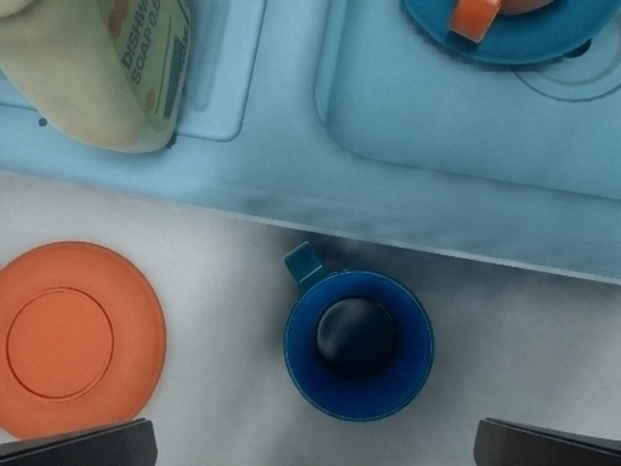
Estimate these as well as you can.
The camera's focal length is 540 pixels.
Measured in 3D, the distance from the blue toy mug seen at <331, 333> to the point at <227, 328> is 0.049 m.
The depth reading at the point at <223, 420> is 0.252 m.
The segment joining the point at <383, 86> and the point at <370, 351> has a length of 0.117 m.
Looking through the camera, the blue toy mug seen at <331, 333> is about 0.251 m away.
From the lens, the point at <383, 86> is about 0.228 m away.
